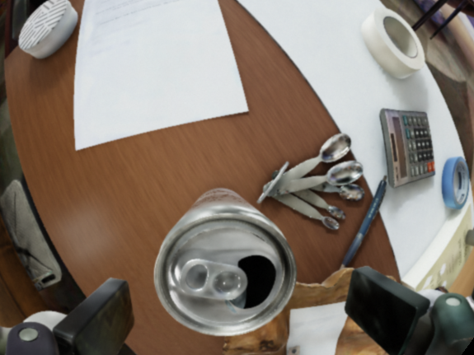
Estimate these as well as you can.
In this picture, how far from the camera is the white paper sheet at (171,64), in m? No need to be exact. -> 0.23 m
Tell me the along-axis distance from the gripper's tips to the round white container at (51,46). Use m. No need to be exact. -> 0.13 m
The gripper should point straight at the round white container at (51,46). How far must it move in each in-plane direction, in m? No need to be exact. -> 0.26 m left and 0.24 m up
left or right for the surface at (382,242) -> right
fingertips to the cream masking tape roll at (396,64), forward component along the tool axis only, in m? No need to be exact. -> 0.11 m
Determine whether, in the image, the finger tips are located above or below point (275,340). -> above
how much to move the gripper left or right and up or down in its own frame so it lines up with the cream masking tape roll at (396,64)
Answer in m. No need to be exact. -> 0.25 m right and 0.20 m up
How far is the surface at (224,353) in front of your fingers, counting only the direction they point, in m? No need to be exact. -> 0.10 m
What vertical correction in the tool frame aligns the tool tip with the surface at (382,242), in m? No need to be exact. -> 0.04 m down
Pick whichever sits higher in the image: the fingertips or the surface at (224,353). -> the fingertips
